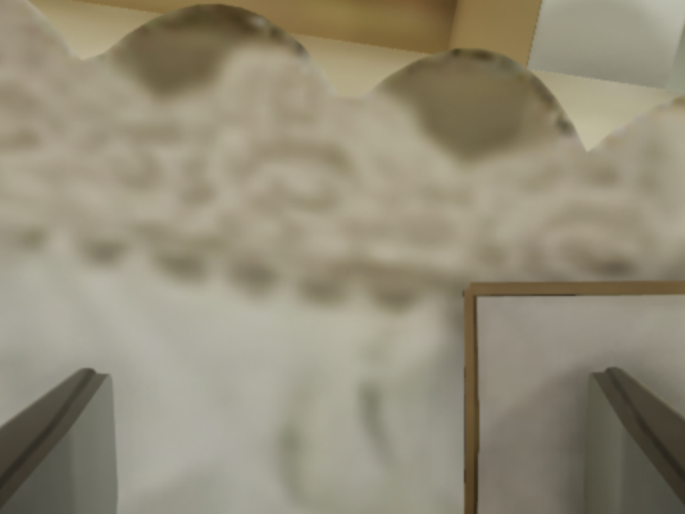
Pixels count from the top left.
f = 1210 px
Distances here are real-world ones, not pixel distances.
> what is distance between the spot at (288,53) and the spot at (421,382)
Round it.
About 3 centimetres
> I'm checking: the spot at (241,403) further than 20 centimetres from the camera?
No
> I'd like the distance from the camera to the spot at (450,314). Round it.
About 11 centimetres
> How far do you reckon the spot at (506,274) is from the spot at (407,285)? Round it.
About 1 centimetre
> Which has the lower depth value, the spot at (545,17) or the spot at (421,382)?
The spot at (421,382)
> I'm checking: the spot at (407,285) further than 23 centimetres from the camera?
No
